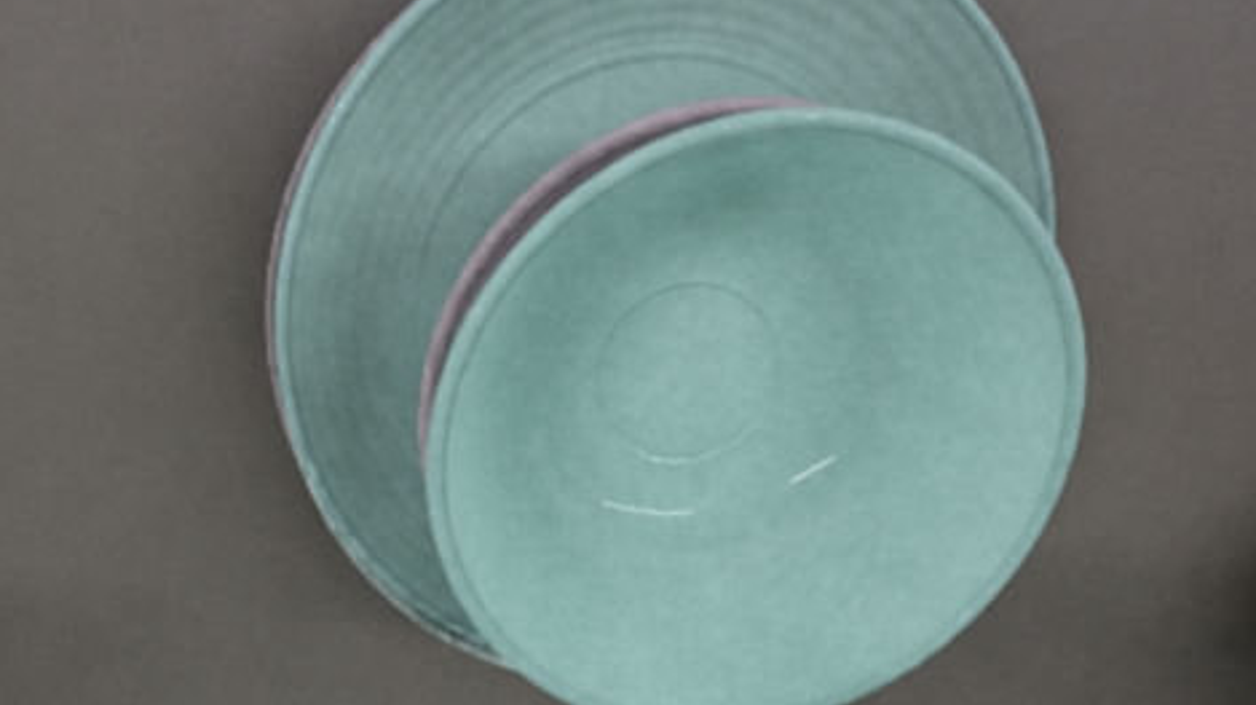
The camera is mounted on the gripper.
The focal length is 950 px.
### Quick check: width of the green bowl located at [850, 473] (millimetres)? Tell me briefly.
Something like 134 mm.

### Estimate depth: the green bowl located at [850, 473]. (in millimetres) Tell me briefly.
Around 243 mm.

